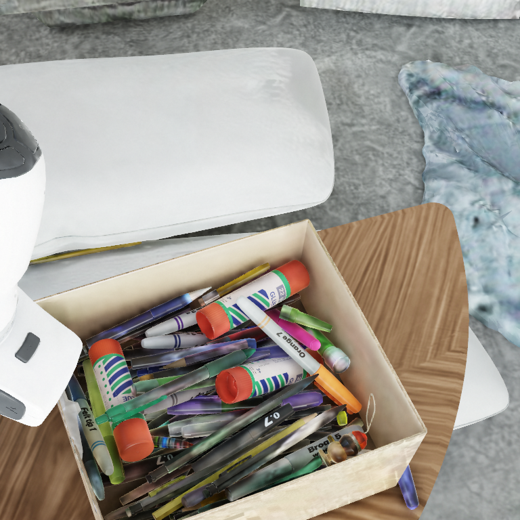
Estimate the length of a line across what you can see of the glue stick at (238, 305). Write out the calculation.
Physical size ≈ 10.3 cm
Opposite edges: (199, 328), (306, 268)
Size in pixels = √((306 - 199)² + (328 - 268)²) = 123 px
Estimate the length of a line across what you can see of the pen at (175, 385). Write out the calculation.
Physical size ≈ 13.8 cm
Opposite edges: (96, 423), (255, 349)
Size in pixels = √((255 - 96)² + (423 - 349)²) = 175 px
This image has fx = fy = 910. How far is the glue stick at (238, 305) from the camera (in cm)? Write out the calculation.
Depth = focal length × physical size / size in pixels = 910 × 10.3 / 123 = 76.2 cm
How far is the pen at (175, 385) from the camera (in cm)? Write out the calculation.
Depth = focal length × physical size / size in pixels = 910 × 13.8 / 175 = 71.8 cm
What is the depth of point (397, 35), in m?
1.752
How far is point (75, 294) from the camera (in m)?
0.691
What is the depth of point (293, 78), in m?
1.389
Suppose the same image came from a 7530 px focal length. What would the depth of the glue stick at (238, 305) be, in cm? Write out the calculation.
Depth = focal length × physical size / size in pixels = 7530 × 10.3 / 123 = 630.6 cm
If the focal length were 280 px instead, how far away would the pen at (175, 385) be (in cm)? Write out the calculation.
Depth = focal length × physical size / size in pixels = 280 × 13.8 / 175 = 22.1 cm
